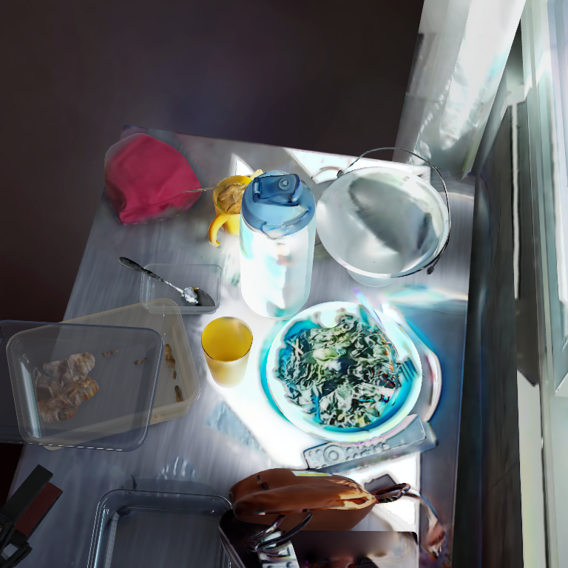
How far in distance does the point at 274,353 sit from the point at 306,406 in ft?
0.31

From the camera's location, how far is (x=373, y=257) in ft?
5.20

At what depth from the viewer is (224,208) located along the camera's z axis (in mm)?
1556

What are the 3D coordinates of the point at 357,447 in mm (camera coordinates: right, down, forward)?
(109, 242, 1398)

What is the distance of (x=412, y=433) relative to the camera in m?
1.41

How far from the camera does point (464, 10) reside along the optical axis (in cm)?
147.2

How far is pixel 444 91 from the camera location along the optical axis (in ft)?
5.34

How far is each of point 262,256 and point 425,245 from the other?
29.6 cm

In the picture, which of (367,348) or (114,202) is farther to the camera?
(114,202)

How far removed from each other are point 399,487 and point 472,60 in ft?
2.21

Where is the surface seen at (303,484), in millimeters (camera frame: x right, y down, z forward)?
(26, 271, 1279)

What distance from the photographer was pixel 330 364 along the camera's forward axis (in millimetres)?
1450

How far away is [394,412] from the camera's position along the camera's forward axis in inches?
56.08

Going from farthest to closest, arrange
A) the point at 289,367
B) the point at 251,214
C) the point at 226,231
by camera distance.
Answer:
the point at 226,231
the point at 289,367
the point at 251,214

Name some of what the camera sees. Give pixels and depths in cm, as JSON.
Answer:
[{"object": "clear plastic container", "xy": [58, 361], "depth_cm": 127.9}, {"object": "round container", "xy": [370, 228], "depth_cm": 158.4}, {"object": "small brown bag", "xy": [313, 510], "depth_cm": 121.1}, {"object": "grey remote", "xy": [370, 447], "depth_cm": 139.8}]

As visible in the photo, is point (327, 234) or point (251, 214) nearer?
point (251, 214)

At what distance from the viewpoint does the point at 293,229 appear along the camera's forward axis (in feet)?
4.31

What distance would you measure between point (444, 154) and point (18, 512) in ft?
3.19
